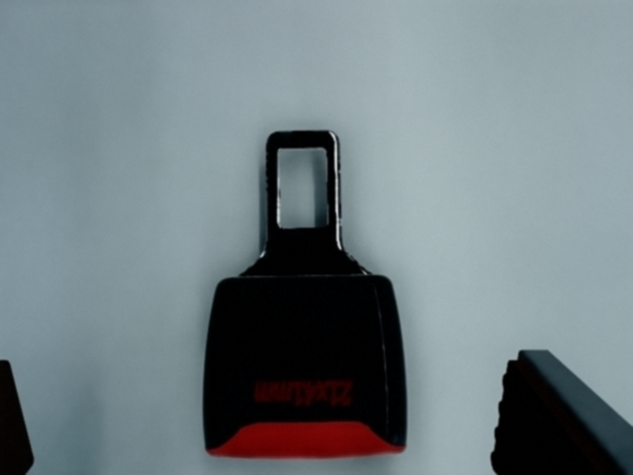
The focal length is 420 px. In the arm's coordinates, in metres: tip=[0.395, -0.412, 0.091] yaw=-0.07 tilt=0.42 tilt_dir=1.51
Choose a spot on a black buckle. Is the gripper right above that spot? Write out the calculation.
Black buckle: pixel (300, 368)
Going straight down, the gripper lands at: (277, 351)
Gap right in the picture: about 0.005 m
Gap up in the picture: about -0.004 m
Picture right, in the arm's axes = (cos(yaw), sin(yaw)) = (cos(-0.07), sin(-0.07)) = (0.998, -0.070)
Picture up, in the arm's axes = (-sin(yaw), cos(yaw)) = (0.070, 0.998)
Move = gap right * picture right + gap up * picture up = 0.005 * (0.998, -0.070) + (-0.004) * (0.070, 0.998) = (0.005, -0.004) m
New position = tip + move = (0.395, -0.412) + (0.005, -0.004) = (0.400, -0.416) m
Length of the move = sqrt(0.005^2 + (-0.004)^2) = 0.006 m
Lined up (within 0.02 m)? 0.006 < 0.02, so yes
